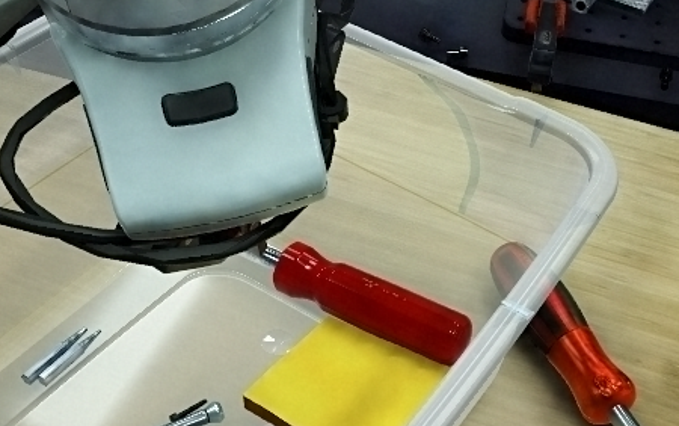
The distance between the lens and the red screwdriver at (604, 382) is 50 cm.
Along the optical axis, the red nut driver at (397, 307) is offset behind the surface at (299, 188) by 21 cm.
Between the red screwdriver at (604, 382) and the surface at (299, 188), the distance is 25 cm.
